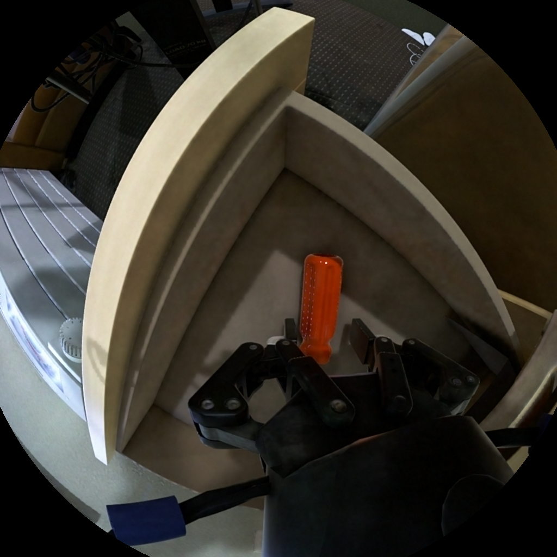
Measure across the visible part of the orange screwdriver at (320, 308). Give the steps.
True size ≈ 2.8 cm
Edge pixels: (301, 307), (338, 310)
Apparent size = sqrt((338 - 301)^2 + (310 - 307)^2) = 37 px
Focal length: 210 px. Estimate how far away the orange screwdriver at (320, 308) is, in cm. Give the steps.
Depth = focal length * true size / apparent size = 210 * 2.8 / 37 = 15.9 cm
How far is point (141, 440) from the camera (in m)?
0.157
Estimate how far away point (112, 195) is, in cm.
65.9
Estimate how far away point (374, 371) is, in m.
0.098
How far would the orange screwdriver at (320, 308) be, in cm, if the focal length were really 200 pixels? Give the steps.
Depth = focal length * true size / apparent size = 200 * 2.8 / 37 = 15.1 cm
